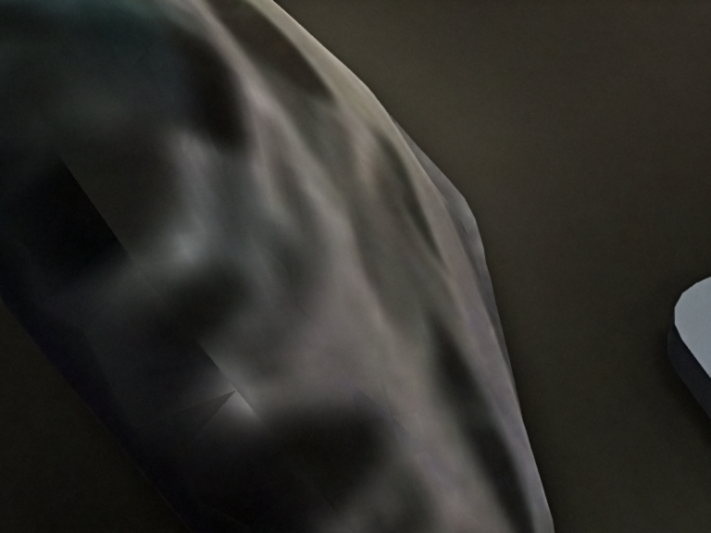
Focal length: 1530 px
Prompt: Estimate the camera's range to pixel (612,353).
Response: ~35.6 centimeters

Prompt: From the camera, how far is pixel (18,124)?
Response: ~25.0 centimeters

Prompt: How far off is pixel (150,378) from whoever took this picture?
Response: ~25.7 centimeters

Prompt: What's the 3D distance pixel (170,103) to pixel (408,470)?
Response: ~7.7 centimeters

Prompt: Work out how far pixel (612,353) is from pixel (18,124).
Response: ~16.3 centimeters

